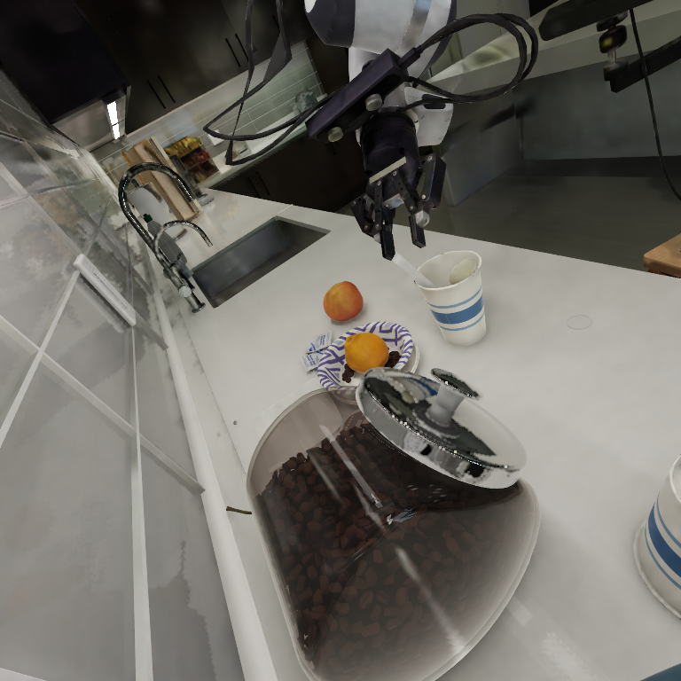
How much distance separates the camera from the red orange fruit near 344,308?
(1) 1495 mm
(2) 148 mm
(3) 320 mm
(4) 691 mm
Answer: 4
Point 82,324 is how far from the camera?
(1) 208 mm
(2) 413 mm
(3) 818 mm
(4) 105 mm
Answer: 2
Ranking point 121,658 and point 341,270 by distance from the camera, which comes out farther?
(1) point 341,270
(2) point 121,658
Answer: 1
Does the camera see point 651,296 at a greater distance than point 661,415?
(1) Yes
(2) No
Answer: 1
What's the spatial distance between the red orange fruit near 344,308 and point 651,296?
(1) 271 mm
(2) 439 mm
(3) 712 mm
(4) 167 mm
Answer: 2
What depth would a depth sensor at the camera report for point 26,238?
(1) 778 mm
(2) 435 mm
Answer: 2
